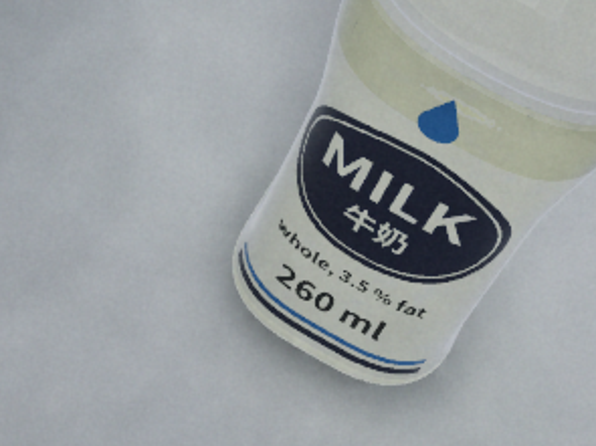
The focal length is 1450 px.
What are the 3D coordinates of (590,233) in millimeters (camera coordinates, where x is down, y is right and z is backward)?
(2, 66, -327)

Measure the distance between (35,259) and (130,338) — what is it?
25mm

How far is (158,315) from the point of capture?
0.933 feet

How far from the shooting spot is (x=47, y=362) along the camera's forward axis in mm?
272

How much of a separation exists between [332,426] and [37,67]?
100 mm

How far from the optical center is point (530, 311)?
0.31 meters

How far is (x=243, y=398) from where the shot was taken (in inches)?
11.02

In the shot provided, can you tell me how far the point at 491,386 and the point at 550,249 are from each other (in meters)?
0.04

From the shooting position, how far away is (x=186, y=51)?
1.058 feet

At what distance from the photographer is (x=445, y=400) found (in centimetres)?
29.2

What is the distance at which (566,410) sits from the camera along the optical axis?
0.30 meters

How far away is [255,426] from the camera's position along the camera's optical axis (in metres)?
0.28

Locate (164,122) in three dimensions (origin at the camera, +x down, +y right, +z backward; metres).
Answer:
(-0.022, -0.029, -0.310)

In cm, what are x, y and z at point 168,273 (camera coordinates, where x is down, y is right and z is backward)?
(1.0, -2.6, -29.0)

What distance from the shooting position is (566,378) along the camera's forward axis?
30.4cm
